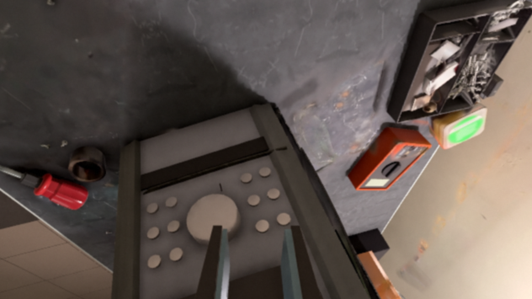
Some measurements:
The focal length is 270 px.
What does the orange meter seen at (x=403, y=155) measure lengthwise, in inches? 4.9
In three-dimensional space, how far apart are the orange meter seen at (x=403, y=155) and the small brown tape roll seen at (x=81, y=154), in inches? 17.1
closer one? the orange meter seen at (x=403, y=155) / the small brown tape roll seen at (x=81, y=154) small brown tape roll
